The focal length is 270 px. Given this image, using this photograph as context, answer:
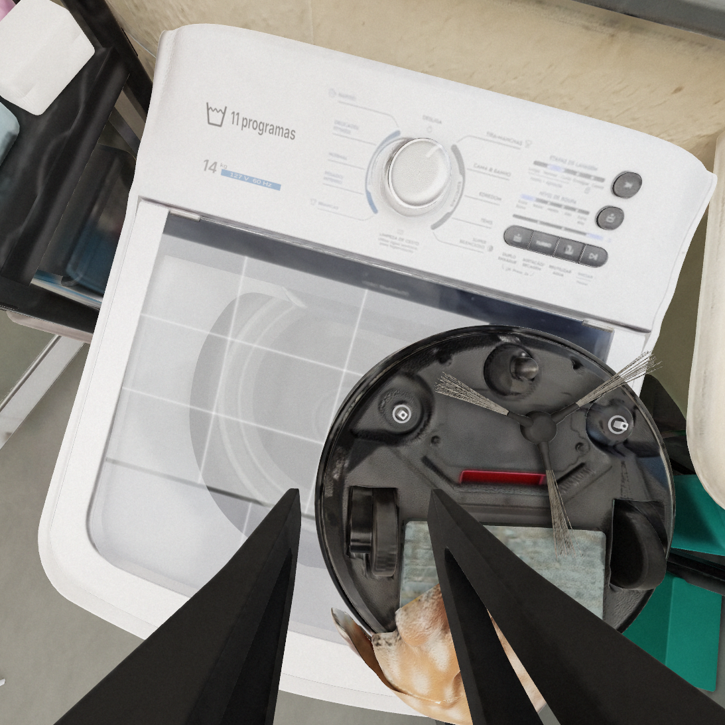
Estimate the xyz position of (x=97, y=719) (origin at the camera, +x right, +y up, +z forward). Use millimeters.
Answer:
(-28, -37, 26)

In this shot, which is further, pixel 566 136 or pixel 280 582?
pixel 566 136

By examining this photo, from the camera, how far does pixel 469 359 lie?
0.726 ft

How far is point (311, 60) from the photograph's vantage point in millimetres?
253

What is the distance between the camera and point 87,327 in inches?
12.13

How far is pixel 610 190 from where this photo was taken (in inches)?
11.04

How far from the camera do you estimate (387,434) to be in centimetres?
22.3

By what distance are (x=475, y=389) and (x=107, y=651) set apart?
1.848 m

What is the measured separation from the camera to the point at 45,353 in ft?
3.875

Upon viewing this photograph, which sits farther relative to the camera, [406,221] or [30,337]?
[30,337]

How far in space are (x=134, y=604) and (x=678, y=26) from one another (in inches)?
29.53

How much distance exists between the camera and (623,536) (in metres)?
0.221

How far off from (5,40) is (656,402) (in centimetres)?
152.1

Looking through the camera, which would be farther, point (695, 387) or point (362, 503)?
point (695, 387)

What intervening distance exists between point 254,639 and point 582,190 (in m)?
0.394

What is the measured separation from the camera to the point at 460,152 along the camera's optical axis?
0.892 ft

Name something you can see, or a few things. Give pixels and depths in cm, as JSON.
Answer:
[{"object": "white top loading washing machine", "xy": [280, 175], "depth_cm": 27.7}, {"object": "black side brush", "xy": [534, 428], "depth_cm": 21.3}, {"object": "washing machine dial", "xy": [423, 170], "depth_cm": 25.7}]

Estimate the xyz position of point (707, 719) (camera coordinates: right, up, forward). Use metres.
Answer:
(0.036, -0.037, 0.030)
